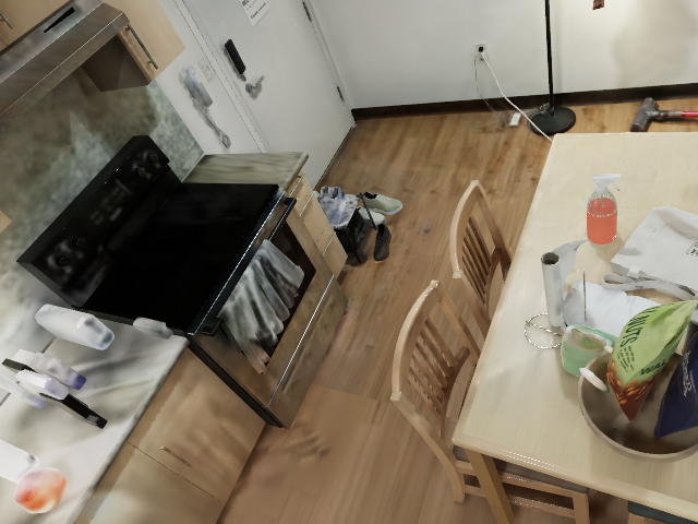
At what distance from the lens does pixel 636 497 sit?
3.770ft

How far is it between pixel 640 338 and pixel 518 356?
38.1 cm

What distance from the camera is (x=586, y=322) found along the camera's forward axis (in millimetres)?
1457

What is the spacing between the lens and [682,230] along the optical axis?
1.489 m

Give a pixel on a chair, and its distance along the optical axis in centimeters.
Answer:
(402, 353), 148.1 centimeters

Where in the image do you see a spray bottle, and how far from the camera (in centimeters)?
(599, 207), 151.0 centimeters

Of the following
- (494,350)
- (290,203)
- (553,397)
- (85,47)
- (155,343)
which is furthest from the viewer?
(290,203)

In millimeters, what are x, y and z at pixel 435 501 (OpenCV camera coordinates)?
(339, 937, 2005)

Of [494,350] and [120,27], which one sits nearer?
[494,350]

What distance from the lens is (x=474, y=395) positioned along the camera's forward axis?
1430mm

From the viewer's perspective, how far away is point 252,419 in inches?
91.07

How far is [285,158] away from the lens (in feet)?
7.982

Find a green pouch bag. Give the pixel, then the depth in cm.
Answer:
[632, 369], 111.6 cm

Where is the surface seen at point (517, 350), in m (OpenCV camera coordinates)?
(0.485, 0.256, 1.475)

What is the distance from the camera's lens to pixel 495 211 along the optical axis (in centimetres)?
291.3

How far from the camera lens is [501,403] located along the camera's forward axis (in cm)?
139.1

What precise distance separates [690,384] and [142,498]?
68.16 inches

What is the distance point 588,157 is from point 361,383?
1.399m

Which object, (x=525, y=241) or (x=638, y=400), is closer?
(x=638, y=400)

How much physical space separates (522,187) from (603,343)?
1.859m
